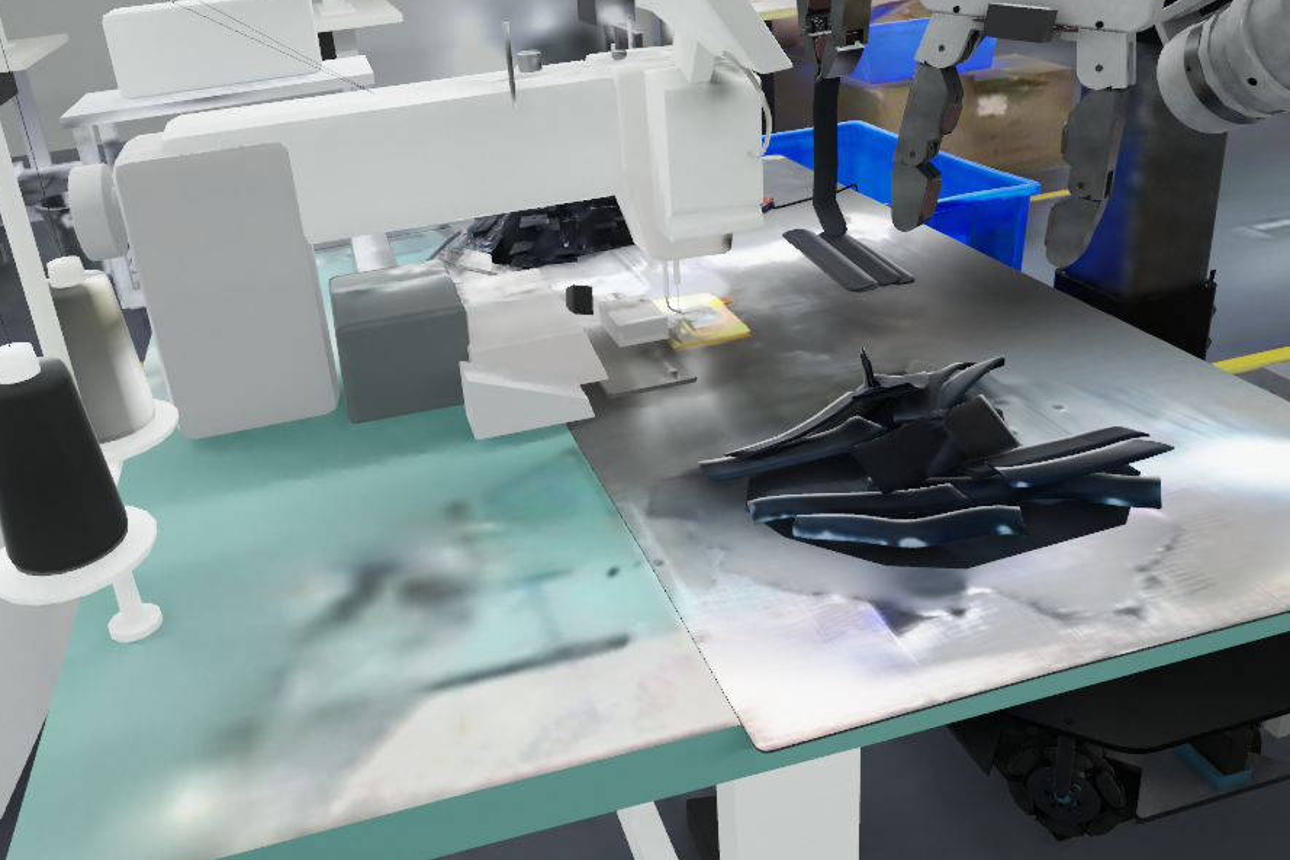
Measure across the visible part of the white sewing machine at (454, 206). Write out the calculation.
Physical size ≈ 56.2 cm
Endpoints: (143, 295), (761, 119)
Size in pixels = √((761 − 143)² + (295 − 119)²) = 643 px
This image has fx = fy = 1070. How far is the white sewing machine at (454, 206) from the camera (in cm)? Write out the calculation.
Distance from the camera = focal length × physical size / size in pixels = 1070 × 56.2 / 643 = 93.5 cm
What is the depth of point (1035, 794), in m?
1.516
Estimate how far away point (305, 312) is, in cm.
96.3
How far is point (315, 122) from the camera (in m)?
0.916
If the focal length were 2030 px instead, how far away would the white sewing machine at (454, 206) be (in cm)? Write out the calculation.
Distance from the camera = focal length × physical size / size in pixels = 2030 × 56.2 / 643 = 177.4 cm
